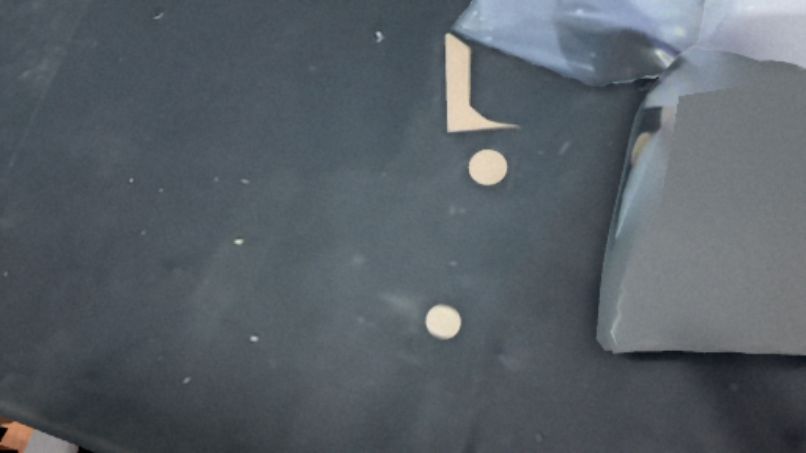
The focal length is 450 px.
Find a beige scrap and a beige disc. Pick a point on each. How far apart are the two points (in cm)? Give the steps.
Beige scrap: at (458, 54), depth ≈ 22.9 cm
Beige disc: at (493, 165), depth ≈ 21.0 cm
Gap in the image plane ≈ 6.1 cm
Depth gap = 22.9 - 21.0 = 1.9 cm
Straight-line distance = √(gap in the image plane² + depth gap²) = √(6.1² + 1.9²) = 6.4 cm
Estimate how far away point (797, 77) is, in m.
0.175
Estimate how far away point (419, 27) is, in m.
0.238
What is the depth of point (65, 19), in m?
0.276
